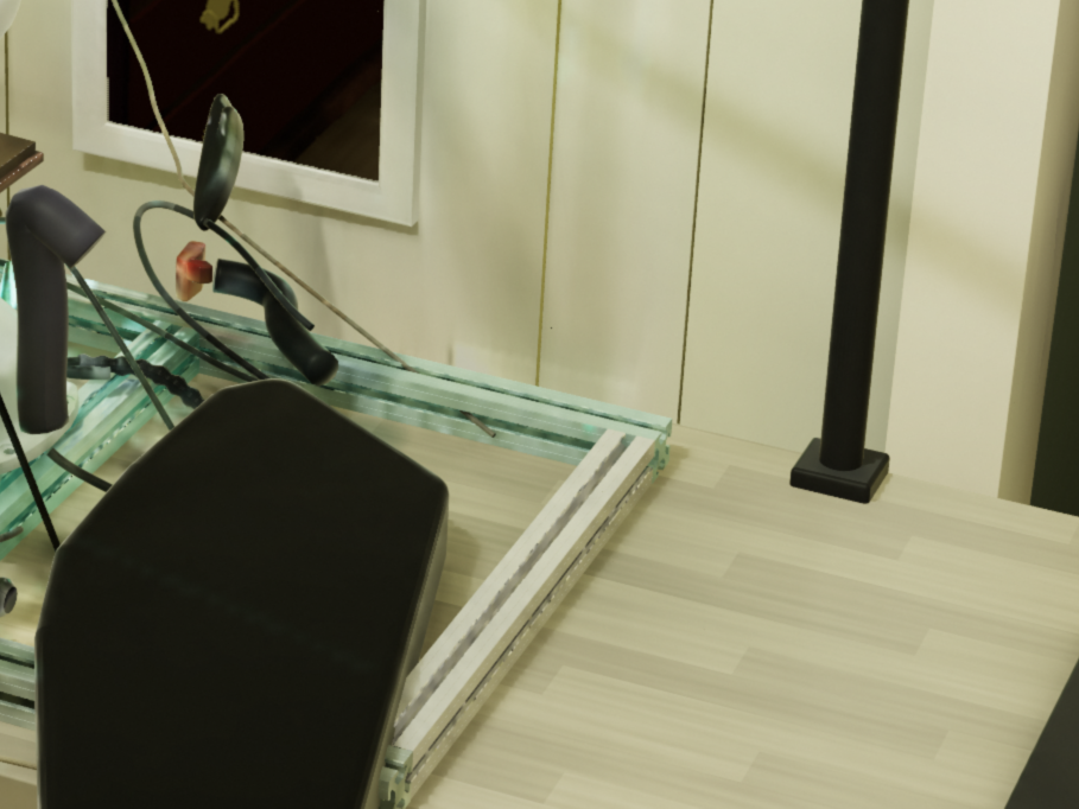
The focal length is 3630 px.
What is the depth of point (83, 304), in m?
2.74
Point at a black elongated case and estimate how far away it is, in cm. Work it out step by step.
Position in the image: (325, 542)
Opposite edges: (45, 593), (436, 593)
Size in pixels = 436 - 45 = 391 px
Actual size: about 25.3 cm
Distance = focal length * actual size / size in pixels = 3630 * 25.3 / 391 = 234.9 cm
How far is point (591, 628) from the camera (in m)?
2.43
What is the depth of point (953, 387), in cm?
324.7
